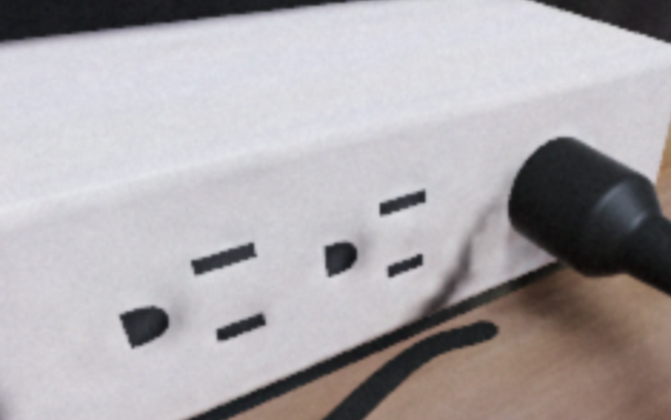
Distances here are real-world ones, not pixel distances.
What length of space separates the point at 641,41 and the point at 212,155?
94 mm

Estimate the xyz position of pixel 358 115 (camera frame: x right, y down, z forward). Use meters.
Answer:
(0.004, -0.014, 0.097)

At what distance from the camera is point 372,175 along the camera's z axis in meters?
0.099

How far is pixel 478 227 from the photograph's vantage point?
115 mm

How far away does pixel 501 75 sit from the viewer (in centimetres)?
11.0

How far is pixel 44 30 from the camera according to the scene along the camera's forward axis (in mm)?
147

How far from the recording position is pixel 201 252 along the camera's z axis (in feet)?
0.300

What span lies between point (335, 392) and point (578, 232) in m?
0.052

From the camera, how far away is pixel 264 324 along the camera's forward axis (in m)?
0.101

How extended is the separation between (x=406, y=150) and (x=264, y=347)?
3.9cm

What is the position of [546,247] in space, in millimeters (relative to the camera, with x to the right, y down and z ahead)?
(40, 7, 110)

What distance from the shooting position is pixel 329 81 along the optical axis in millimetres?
111

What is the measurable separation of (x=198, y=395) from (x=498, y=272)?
6.1 centimetres

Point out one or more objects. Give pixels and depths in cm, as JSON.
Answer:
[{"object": "white power outlet box", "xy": [358, 175], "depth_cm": 9.8}]

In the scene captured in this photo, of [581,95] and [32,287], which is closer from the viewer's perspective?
[32,287]

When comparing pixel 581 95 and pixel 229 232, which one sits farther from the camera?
pixel 581 95

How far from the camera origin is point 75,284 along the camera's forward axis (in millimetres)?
86
